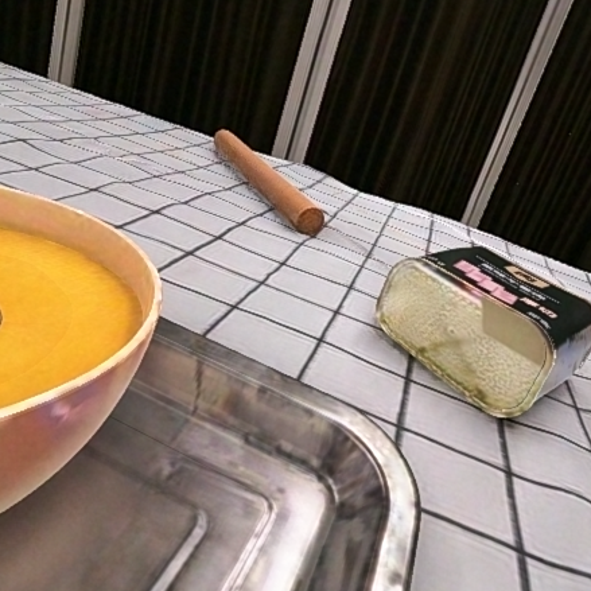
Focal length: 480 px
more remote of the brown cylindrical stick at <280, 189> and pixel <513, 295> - The brown cylindrical stick at <280, 189>.
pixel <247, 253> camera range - 320 mm.
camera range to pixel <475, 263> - 262 mm.
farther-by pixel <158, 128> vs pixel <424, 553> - 409 mm.
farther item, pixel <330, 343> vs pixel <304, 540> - Pixel <330, 343>.
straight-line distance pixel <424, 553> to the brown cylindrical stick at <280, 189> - 308 mm.
